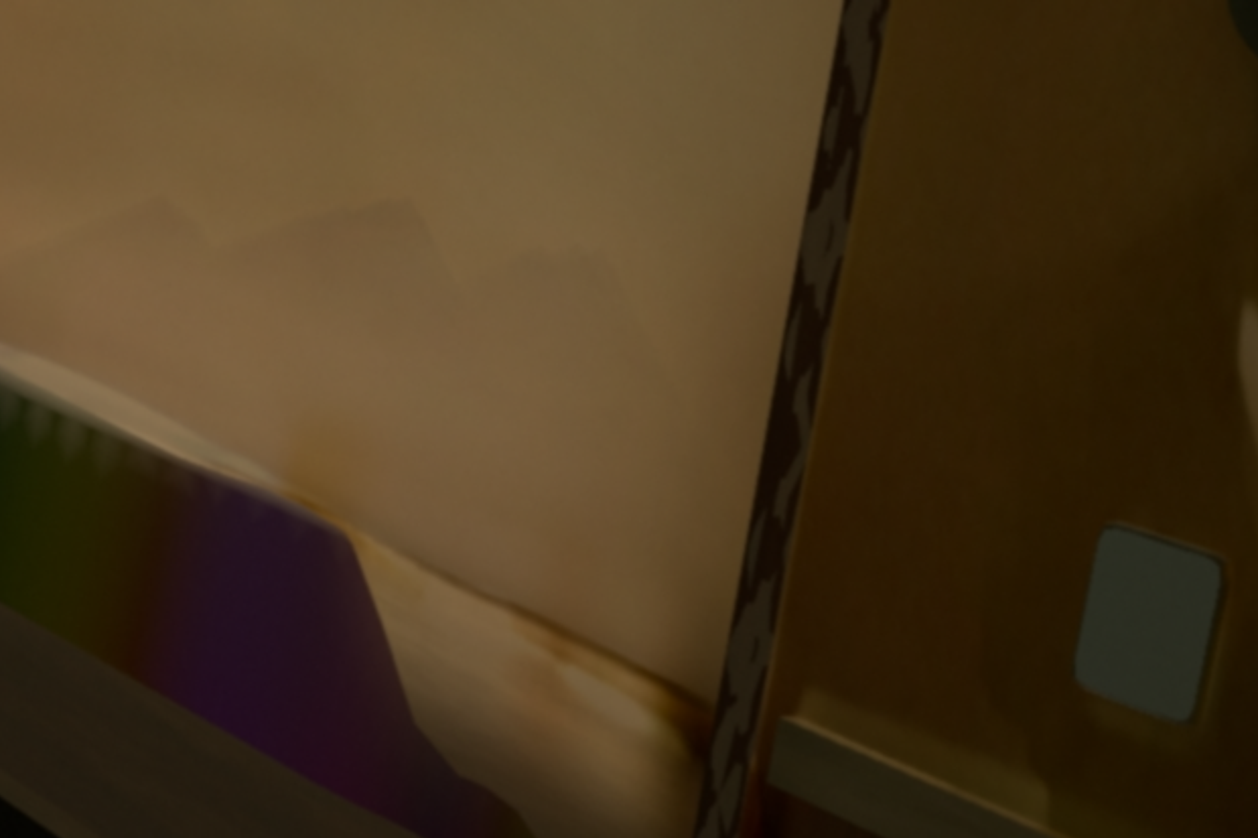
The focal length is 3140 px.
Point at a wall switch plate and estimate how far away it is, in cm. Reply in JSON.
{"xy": [1157, 636], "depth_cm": 153.0}
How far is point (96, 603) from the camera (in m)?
2.431
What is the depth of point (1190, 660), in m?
1.513
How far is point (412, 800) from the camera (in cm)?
207.3
